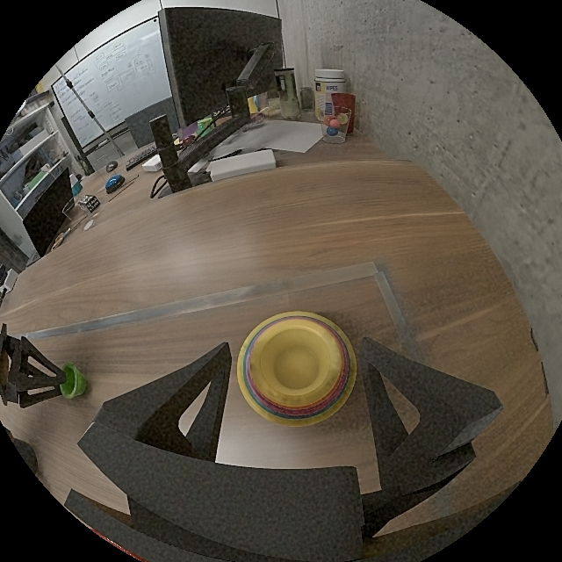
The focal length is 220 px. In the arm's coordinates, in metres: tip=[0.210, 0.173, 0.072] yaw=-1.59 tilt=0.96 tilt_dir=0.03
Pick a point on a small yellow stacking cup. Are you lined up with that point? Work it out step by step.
Small yellow stacking cup: pixel (291, 374)
Spot straight below the gripper: (297, 363)
Error right in the image ≈ -0.005 m
Error up in the image ≈ -0.008 m
Image right, in the arm's axes = (cos(yaw), sin(yaw)) = (cos(-1.59), sin(-1.59)) = (-0.019, -1.000)
Image up, in the arm's axes = (-sin(yaw), cos(yaw)) = (1.000, -0.019)
Move = error right * image right + error up * image up = -0.005 * (-0.019, -1.000) + (-0.008) * (1.000, -0.019) = (-0.008, 0.005) m
Target = tip + move = (0.210, 0.173) + (-0.008, 0.005) = (0.202, 0.178) m
Length of the move = sqrt((-0.008)^2 + 0.005^2) = 0.009 m
Lined up (within 0.02 m)? 0.009 < 0.02, so yes
